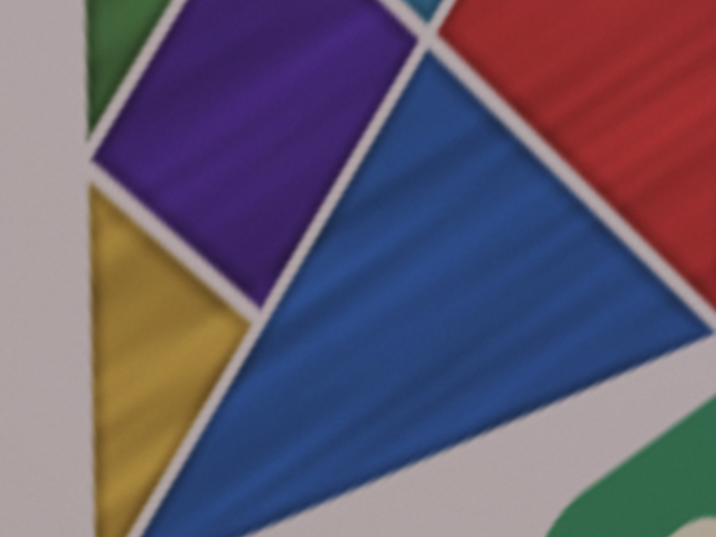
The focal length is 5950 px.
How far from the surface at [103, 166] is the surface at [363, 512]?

41 mm

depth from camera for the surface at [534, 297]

423 mm

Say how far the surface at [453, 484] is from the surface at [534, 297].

14 mm

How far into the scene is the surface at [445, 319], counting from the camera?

417 mm

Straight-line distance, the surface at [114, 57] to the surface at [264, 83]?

15 mm

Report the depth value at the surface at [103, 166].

388 mm

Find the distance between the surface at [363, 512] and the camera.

416 mm

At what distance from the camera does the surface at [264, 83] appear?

397 mm

